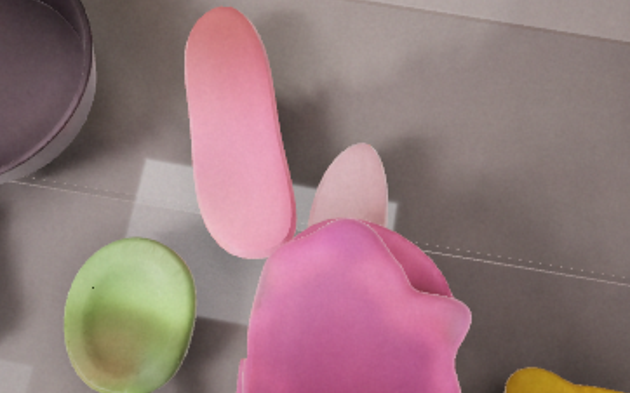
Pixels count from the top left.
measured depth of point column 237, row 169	14.2cm
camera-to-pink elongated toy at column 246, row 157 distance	14.3cm
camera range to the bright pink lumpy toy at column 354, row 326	9.9cm
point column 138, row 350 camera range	13.6cm
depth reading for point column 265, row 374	9.8cm
